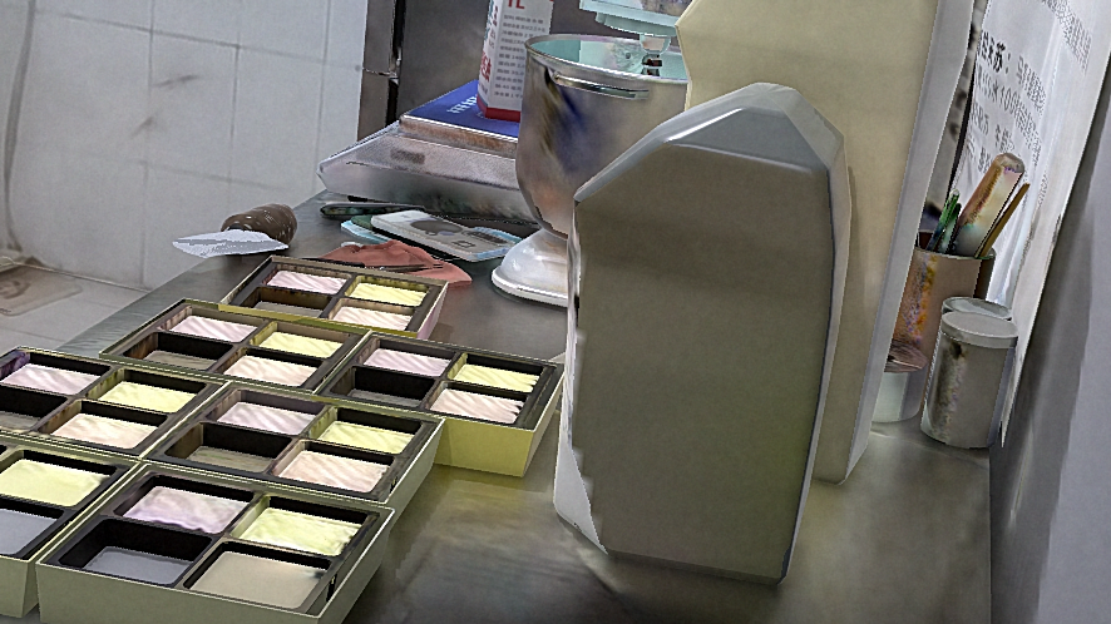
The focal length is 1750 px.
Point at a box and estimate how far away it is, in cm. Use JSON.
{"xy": [324, 281], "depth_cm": 169.2}
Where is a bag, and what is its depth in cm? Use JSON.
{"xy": [727, 192], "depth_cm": 119.8}
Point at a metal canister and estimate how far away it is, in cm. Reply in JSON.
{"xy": [973, 355], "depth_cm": 155.5}
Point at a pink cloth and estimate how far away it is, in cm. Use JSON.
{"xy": [368, 254], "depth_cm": 183.7}
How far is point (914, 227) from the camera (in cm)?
144.5
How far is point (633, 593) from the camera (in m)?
1.223
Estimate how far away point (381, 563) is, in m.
1.212
